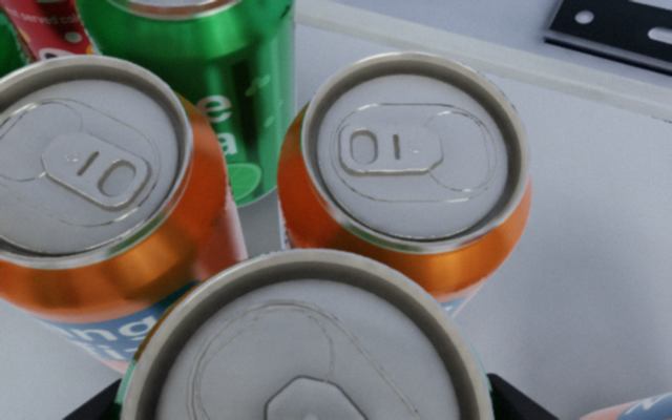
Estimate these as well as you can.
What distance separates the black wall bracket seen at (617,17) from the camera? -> approximately 29.5cm
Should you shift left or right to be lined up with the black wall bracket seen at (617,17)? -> right
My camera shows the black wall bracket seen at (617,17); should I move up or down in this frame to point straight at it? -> up
